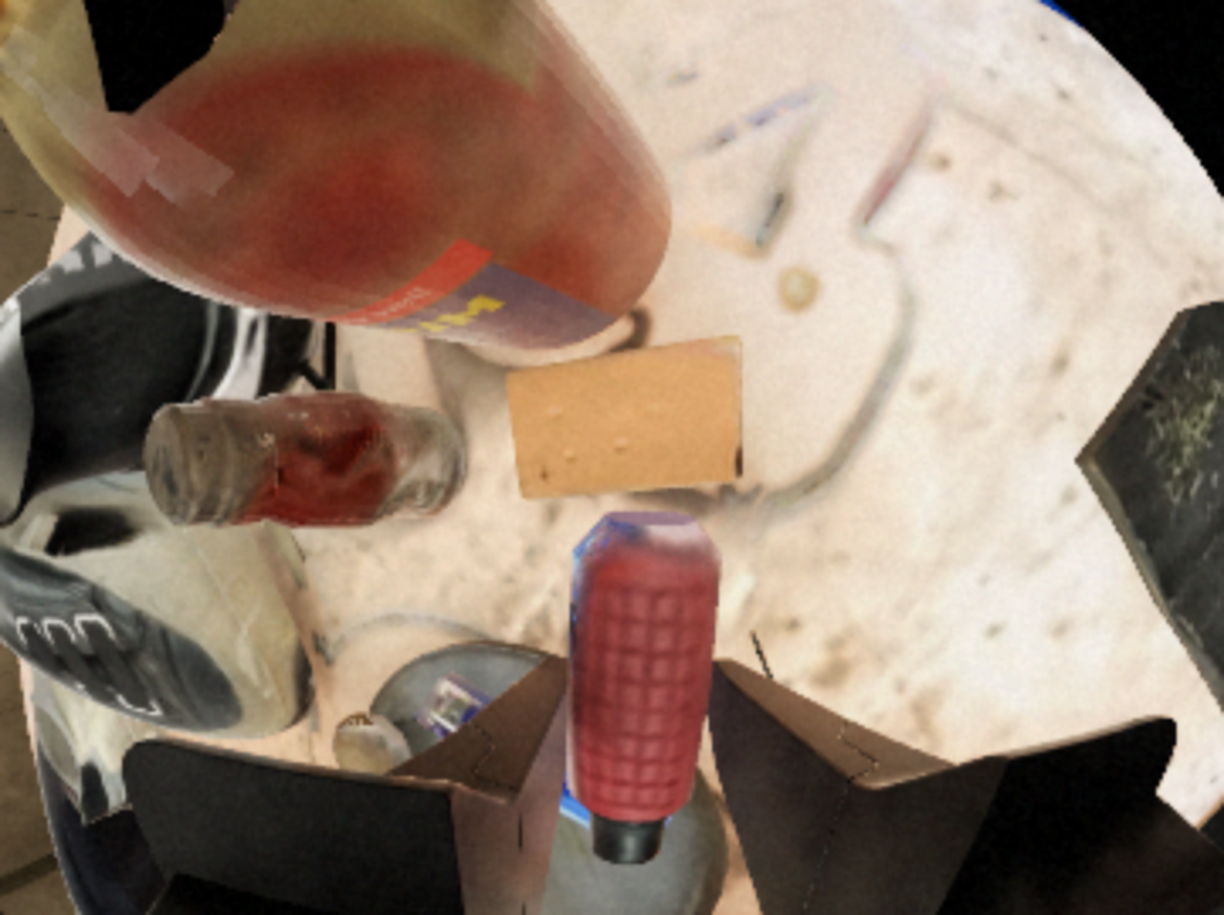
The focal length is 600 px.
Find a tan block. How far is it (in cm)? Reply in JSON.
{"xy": [676, 388], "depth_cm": 14.0}
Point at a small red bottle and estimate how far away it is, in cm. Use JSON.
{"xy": [320, 465], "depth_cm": 12.3}
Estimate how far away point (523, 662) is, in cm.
16.7
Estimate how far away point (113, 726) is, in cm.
25.5
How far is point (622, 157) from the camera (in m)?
0.099
